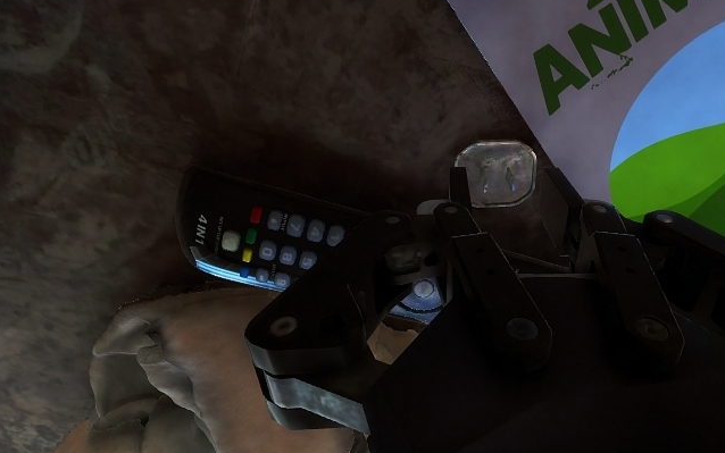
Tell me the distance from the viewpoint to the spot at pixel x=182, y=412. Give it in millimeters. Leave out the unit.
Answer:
244
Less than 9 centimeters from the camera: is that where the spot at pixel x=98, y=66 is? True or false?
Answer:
false
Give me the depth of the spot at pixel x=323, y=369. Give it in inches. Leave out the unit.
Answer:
3.3
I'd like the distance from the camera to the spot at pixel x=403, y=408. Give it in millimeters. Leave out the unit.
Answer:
69
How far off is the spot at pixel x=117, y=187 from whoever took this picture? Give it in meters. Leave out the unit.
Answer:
0.221
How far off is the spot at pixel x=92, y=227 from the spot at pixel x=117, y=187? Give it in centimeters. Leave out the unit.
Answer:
3.0
